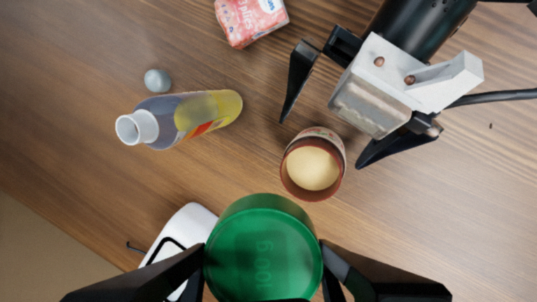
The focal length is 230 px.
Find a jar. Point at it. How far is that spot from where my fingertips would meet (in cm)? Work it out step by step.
Where the fingertips would meet: at (263, 251), depth ≈ 14.1 cm
Jar: at (319, 165), depth ≈ 23.8 cm
Ahead = object depth - fingertip depth = 23.8 - 14.1 = 9.7 cm
Right of the fingertips ≈ 5.6 cm
Down from the fingertips ≈ -4.6 cm
Total distance = sqrt(ahead^2 + right^2 + down^2) = sqrt(9.7^2 + 5.6^2 + (-4.6)^2) = 12.1 cm
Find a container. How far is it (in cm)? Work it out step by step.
Pixel: (192, 119)
Edge pixels: (171, 93), (187, 140)
Size in the image = sqrt((187 - 171)^2 + (140 - 93)^2) = 50 px
Actual size ≈ 4.5 cm
Distance from the camera = focal length * actual size / size in the image = 230 * 4.5 / 50 = 20.7 cm
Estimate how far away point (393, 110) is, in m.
0.12
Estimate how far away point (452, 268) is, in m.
0.29
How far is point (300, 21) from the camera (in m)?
0.26
